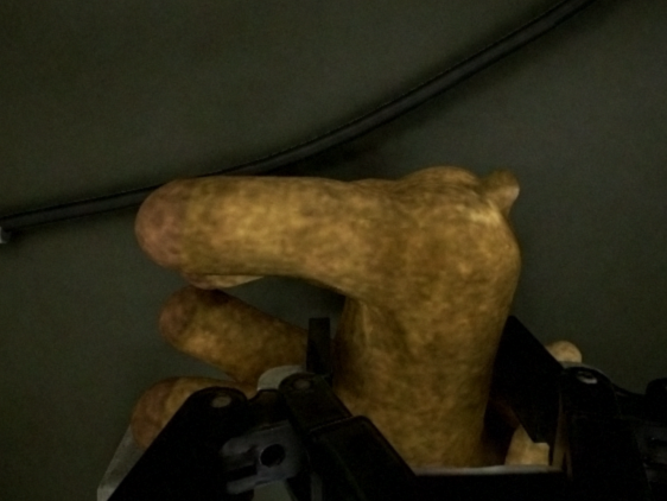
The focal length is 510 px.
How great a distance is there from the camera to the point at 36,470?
25.2 centimetres

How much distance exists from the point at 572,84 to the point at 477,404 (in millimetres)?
134

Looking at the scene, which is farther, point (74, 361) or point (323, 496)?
point (74, 361)

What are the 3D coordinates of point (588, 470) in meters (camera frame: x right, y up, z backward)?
(0.043, -0.038, -0.087)

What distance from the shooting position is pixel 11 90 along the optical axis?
20.3 centimetres

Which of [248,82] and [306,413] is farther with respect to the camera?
[248,82]

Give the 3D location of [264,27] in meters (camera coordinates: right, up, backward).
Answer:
(-0.027, 0.086, -0.197)

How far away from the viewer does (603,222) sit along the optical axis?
220mm

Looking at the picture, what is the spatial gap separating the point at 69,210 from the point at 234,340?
94 mm

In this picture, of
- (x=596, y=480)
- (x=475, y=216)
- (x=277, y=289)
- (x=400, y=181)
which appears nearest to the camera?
(x=596, y=480)

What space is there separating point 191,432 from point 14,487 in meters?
0.212

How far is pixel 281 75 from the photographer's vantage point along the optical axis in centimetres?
20.2

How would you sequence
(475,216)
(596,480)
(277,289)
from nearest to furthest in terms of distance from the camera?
(596,480) → (475,216) → (277,289)

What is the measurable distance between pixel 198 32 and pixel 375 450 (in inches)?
6.71

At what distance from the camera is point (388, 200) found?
0.138m

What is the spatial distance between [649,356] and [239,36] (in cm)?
23.1

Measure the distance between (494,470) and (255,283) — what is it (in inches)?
5.78

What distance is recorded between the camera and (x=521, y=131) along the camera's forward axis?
209 millimetres

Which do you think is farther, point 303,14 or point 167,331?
point 303,14

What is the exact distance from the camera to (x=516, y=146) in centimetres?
21.0

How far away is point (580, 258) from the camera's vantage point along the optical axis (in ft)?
0.735

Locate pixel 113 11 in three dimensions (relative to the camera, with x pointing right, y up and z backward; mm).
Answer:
(-83, 90, -195)

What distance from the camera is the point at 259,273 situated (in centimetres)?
13.8
